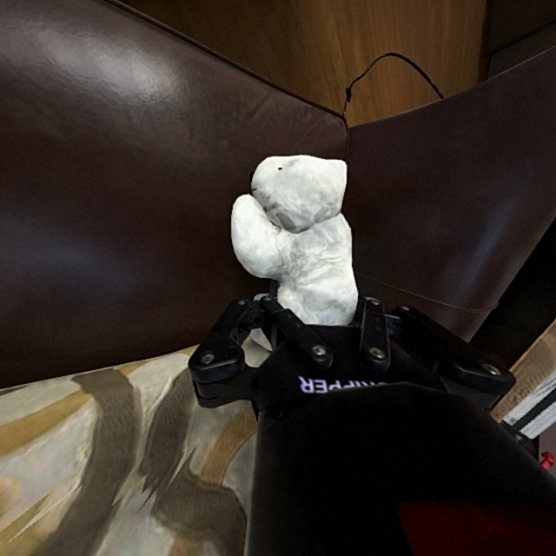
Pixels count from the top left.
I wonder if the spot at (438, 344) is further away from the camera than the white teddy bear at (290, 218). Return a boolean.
False
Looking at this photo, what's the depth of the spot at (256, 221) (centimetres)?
Approximately 13 centimetres.
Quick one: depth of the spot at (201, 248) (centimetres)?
Approximately 17 centimetres.
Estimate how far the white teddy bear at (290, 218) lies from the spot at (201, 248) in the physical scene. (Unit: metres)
Approximately 0.10 metres.
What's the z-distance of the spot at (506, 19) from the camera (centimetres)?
Approximately 81 centimetres.
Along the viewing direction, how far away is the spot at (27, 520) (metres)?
Approximately 0.08 metres.
